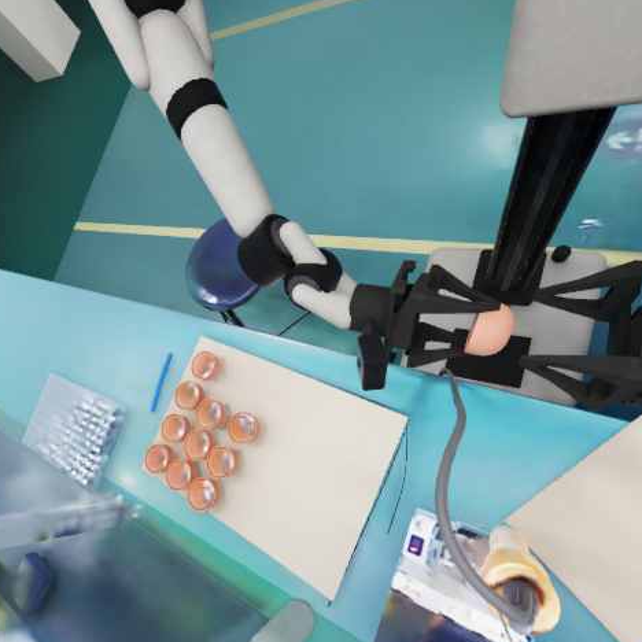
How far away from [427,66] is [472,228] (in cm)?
86.6

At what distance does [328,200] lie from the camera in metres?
1.709

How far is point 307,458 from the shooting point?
1.644 ft

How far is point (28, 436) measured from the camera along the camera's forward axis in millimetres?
718

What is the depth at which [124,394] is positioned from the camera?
685 mm

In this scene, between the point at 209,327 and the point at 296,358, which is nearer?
the point at 296,358

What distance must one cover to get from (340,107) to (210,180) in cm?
174.7

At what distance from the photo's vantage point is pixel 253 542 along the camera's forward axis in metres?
0.469

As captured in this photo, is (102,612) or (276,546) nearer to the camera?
(276,546)

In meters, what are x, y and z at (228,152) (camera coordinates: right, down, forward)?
(-0.102, -0.164, 0.383)

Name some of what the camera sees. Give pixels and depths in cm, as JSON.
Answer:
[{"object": "orange hemispherical shell", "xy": [490, 324], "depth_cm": 34.3}, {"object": "blister tray", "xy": [66, 420], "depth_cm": 69.4}, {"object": "cable", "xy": [450, 542], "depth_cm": 16.3}]

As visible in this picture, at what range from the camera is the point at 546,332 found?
1.000 metres

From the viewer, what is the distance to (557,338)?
0.986m

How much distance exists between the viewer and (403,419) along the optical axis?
1.592ft

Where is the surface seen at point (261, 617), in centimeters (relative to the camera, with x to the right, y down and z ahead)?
(-9.5, 47.4, 42.4)

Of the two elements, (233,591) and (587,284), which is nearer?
(587,284)

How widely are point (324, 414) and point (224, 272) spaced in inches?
30.99

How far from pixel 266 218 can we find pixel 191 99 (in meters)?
0.131
